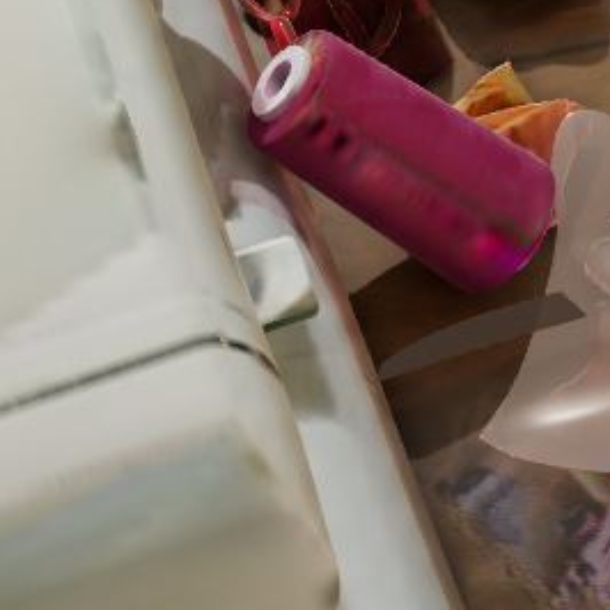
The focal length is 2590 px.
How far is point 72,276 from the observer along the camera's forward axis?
0.669 metres

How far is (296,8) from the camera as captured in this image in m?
1.021

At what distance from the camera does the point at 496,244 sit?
3.052ft

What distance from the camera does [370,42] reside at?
3.344 feet

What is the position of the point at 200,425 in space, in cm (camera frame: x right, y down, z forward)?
(-2.6, 3.0, 65.4)

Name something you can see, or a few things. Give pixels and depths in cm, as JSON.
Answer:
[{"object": "magenta thread spool", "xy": [402, 136], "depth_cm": 90.7}]

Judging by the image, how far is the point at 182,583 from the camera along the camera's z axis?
65.5 cm

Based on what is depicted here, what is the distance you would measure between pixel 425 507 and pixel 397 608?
8.9 centimetres

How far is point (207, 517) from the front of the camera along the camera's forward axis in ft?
2.133

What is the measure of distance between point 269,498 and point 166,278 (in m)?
0.063

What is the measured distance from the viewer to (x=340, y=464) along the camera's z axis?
2.825 ft

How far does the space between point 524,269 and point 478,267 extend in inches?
1.72

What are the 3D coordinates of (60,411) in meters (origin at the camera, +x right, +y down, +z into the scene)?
(-0.061, 0.027, 0.655)

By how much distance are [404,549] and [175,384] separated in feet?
0.717

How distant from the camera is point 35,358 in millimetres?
661
